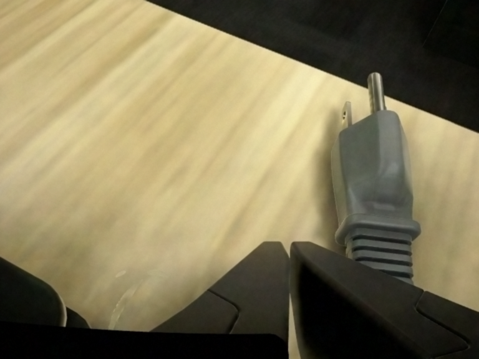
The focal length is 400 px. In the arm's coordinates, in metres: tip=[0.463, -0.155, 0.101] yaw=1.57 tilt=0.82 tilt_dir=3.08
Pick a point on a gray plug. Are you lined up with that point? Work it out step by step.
Gray plug: at (385, 205)
Going straight down, the gripper lands at: (267, 308)
Error right in the picture ≈ 0.033 m
Error up in the picture ≈ 0.024 m
Picture right, in the arm's axes = (cos(yaw), sin(yaw)) = (cos(1.57), sin(1.57)) = (0.001, 1.000)
Picture up, in the arm's axes = (-sin(yaw), cos(yaw)) = (-1.000, 0.001)
Move = error right × picture right + error up × picture up = 0.033 × (0.001, 1.000) + 0.024 × (-1.000, 0.001) = (-0.024, 0.033) m
Goal = tip + move = (0.463, -0.155) + (-0.024, 0.033) = (0.439, -0.122) m
Distance to move = √((-0.024)² + 0.033²) = 0.041 m
Lined up (within 0.02 m)? 0.041 ≥ 0.02, so no
